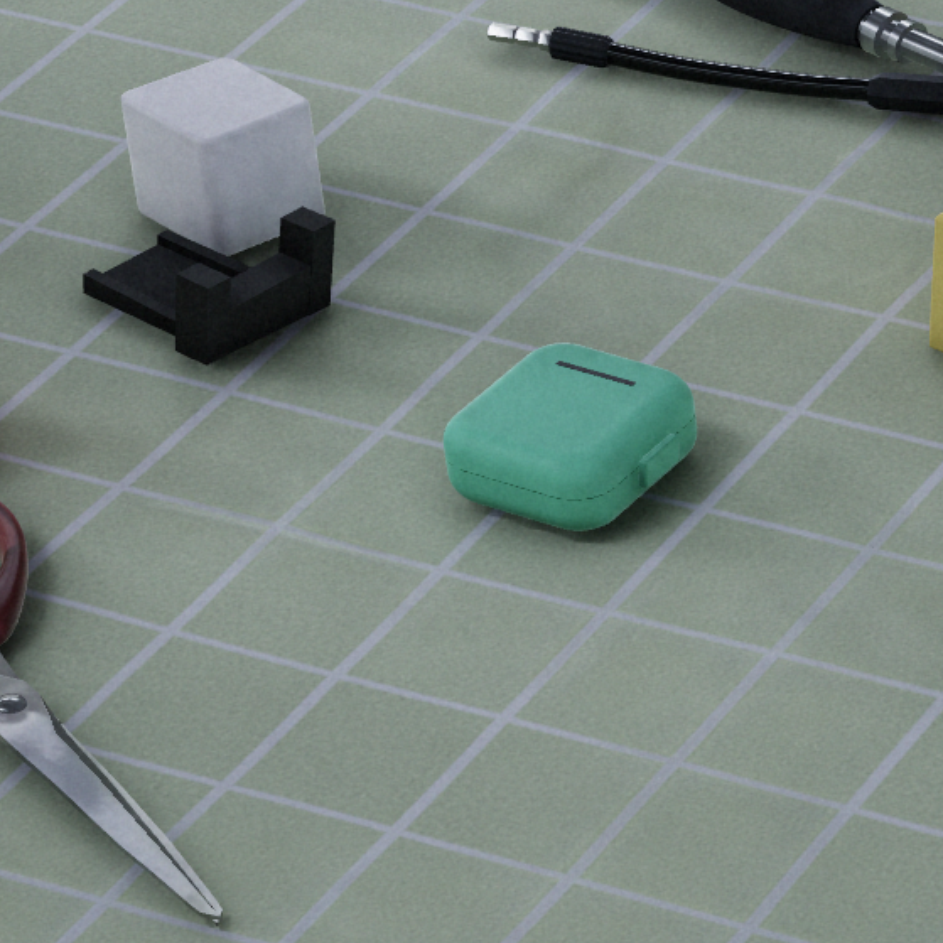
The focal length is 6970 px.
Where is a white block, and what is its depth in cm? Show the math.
Pixel: (262, 167)
Endpoints: (131, 171), (315, 142)
Apparent size = √((315 − 131)² + (171 − 142)²) = 186 px
True size ≈ 4.3 cm
Distance = focal length × true size / apparent size = 6970 × 4.3 / 186 = 161.1 cm
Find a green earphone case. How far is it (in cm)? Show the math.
Pixel: (542, 468)
Endpoints: (465, 406), (674, 466)
Apparent size = √((674 − 465)² + (466 − 406)²) = 217 px
True size ≈ 4.6 cm
Distance = focal length × true size / apparent size = 6970 × 4.6 / 217 = 147.8 cm
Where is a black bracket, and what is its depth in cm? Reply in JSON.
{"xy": [159, 277], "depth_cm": 157.6}
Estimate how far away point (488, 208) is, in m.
1.611
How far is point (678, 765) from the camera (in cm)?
140.2
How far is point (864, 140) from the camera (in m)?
1.638
